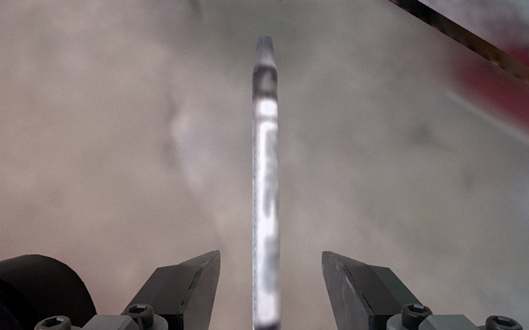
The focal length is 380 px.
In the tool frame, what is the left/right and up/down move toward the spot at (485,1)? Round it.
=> Right 3 inches / up 4 inches
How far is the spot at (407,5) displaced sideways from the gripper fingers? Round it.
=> Right 2 inches
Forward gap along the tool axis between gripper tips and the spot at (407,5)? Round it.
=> 1 inch
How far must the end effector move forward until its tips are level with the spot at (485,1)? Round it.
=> 1 inch
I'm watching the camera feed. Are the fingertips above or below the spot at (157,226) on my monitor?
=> Below
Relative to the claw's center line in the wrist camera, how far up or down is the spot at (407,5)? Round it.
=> Up 4 inches
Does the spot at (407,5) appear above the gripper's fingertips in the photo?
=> Yes
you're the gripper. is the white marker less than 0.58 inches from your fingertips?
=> No
